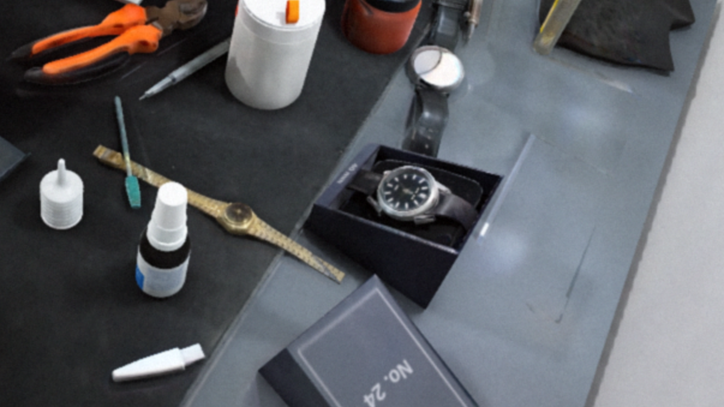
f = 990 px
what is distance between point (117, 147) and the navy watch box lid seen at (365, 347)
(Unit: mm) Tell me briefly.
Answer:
Approximately 250 millimetres.
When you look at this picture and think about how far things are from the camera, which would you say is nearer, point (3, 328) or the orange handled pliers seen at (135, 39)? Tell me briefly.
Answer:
That's point (3, 328).
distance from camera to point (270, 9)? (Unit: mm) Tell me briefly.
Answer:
Its depth is about 714 millimetres.
